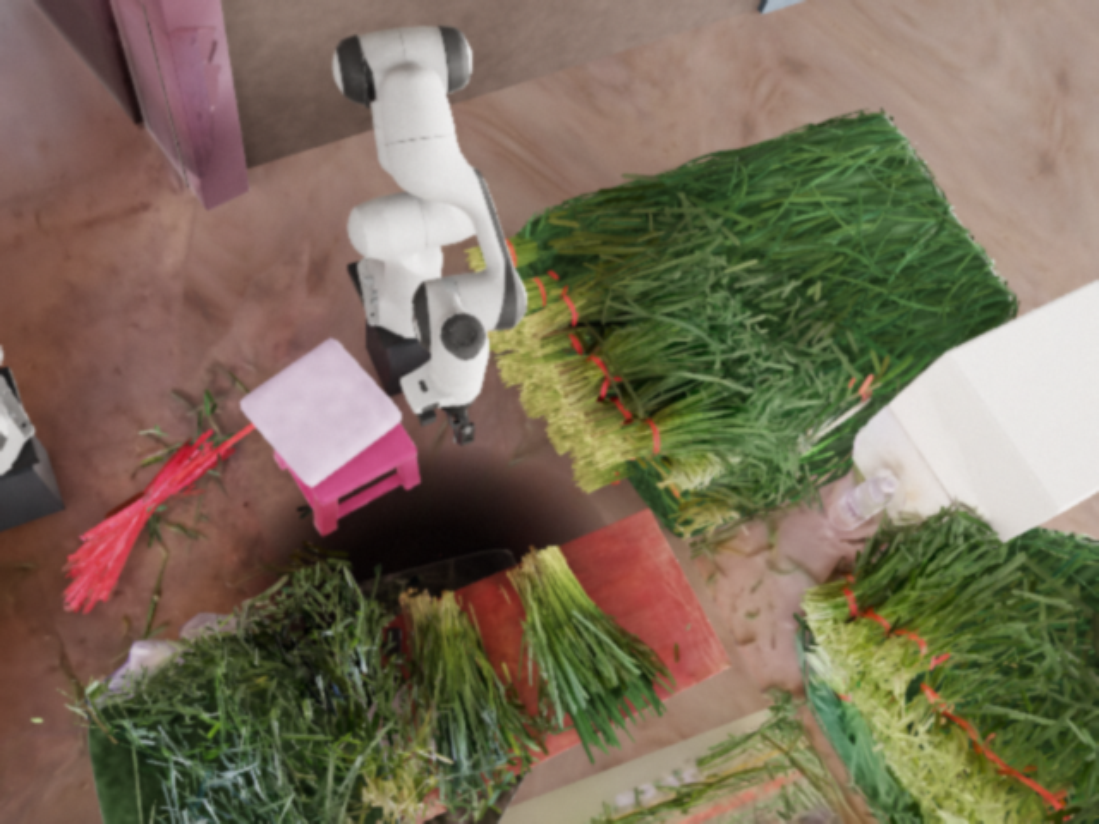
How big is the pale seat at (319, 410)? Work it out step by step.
Real size ≈ 24.1 cm
Edge pixels: (273, 446), (367, 375)
Size in pixels = √((367 - 273)² + (446 - 375)²) = 118 px
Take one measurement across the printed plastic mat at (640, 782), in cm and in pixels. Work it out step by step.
Real size ≈ 9.6 cm
Edge pixels: (632, 760), (650, 806)
Size in pixels = √((650 - 632)² + (806 - 760)²) = 49 px
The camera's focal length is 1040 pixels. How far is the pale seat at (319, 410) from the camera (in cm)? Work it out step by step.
Distance from the camera = focal length · real size / size in pixels = 1040 · 24.1 / 118 = 212.4 cm
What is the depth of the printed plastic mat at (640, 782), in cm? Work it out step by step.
Distance from the camera = focal length · real size / size in pixels = 1040 · 9.6 / 49 = 203.8 cm
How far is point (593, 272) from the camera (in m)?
2.206
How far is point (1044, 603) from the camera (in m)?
2.067
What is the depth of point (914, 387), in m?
2.160
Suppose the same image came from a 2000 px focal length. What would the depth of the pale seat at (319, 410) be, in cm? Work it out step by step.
Distance from the camera = focal length · real size / size in pixels = 2000 · 24.1 / 118 = 408.5 cm
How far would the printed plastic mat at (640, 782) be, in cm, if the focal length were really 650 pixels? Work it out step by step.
Distance from the camera = focal length · real size / size in pixels = 650 · 9.6 / 49 = 127.3 cm
